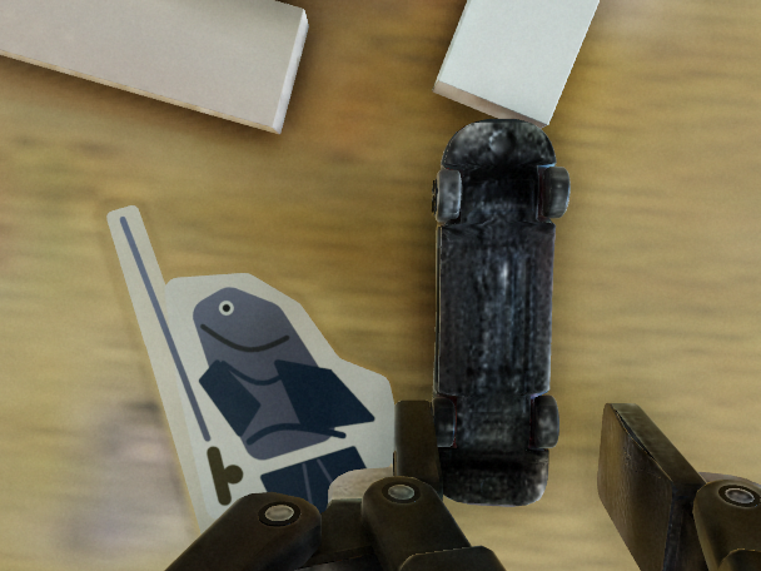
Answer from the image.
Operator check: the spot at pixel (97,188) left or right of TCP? Left
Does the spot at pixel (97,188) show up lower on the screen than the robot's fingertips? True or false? False
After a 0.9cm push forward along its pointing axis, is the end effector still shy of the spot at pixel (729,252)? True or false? True
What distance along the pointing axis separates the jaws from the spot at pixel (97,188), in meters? Around 0.021m
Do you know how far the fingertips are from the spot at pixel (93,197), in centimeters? Around 10.6cm
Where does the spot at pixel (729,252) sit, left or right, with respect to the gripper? Right
